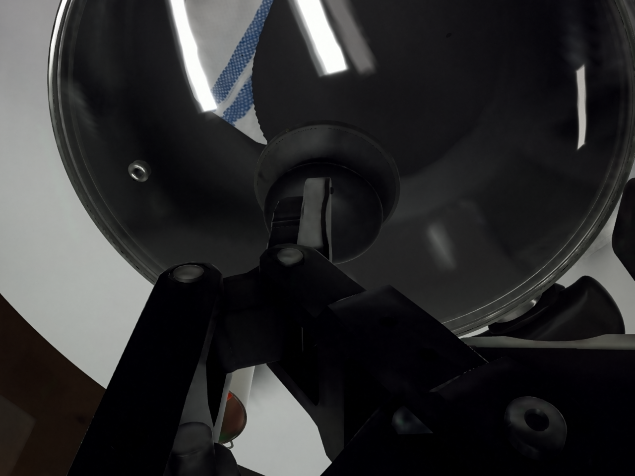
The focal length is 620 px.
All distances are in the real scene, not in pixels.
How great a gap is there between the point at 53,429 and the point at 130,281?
0.34m

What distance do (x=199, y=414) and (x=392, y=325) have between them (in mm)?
33

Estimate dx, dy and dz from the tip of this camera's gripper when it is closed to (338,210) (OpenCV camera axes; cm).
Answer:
(-3.3, 0.1, 5.5)

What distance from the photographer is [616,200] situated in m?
0.26

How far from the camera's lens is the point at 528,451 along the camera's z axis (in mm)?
68

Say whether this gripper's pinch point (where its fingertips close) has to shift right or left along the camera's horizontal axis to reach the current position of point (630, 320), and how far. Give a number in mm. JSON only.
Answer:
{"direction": "right", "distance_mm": 188}

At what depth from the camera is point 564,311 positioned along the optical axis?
0.31 metres

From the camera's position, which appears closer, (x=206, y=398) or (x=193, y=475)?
(x=193, y=475)

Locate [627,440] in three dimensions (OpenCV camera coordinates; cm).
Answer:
(4.0, 2.6, 8.0)

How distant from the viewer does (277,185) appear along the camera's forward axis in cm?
22.7

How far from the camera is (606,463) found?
0.08m

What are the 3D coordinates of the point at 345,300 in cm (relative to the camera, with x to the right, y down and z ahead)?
(0.4, 1.0, 9.7)

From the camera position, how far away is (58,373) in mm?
748

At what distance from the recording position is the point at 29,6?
1.159 ft

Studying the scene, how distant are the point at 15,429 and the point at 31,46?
1.537 feet

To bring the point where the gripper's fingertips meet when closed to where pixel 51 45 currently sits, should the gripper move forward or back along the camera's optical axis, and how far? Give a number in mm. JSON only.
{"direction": "forward", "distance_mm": 77}

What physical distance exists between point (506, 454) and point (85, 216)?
42.4 centimetres

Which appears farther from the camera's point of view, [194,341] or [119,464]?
[194,341]

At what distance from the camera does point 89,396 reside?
30.58 inches

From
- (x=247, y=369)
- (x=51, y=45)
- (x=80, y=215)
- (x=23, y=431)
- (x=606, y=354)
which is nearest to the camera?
(x=606, y=354)

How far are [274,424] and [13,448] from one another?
0.30 m

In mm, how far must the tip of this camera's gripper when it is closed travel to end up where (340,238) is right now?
71

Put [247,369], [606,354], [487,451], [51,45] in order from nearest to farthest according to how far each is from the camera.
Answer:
1. [487,451]
2. [606,354]
3. [51,45]
4. [247,369]

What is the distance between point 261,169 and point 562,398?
0.606 ft

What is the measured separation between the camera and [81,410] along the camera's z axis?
0.76 meters

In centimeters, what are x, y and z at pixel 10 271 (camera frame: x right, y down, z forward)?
(-24.3, 2.7, 49.2)

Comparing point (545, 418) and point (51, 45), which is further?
point (51, 45)
